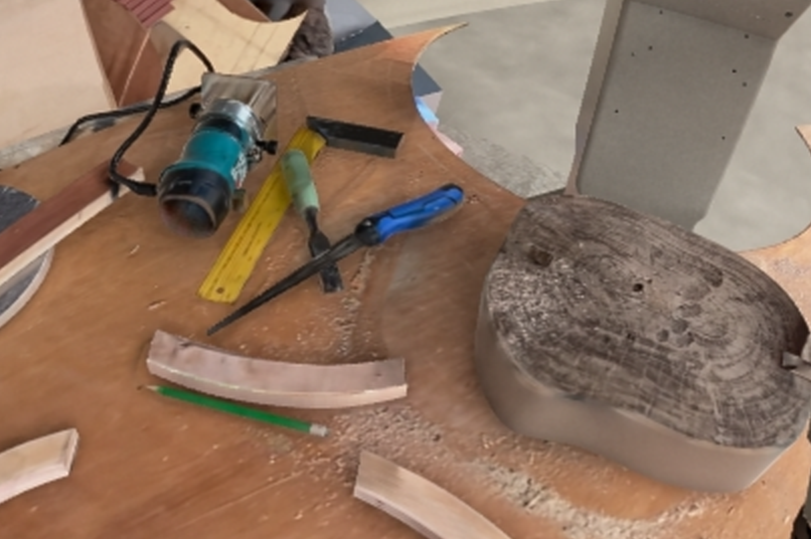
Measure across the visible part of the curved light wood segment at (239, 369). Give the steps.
Real size ≈ 21.3 cm
Edges: (147, 359), (406, 389)
Size in pixels = √((406 - 147)² + (389 - 359)²) = 261 px
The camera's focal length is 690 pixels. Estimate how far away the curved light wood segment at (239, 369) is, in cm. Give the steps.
Depth = focal length · real size / size in pixels = 690 · 21.3 / 261 = 56.3 cm
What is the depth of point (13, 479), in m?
0.452
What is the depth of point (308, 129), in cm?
78.9
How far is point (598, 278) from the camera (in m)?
0.576
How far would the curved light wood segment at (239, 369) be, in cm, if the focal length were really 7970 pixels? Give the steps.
Depth = focal length · real size / size in pixels = 7970 · 21.3 / 261 = 650.4 cm
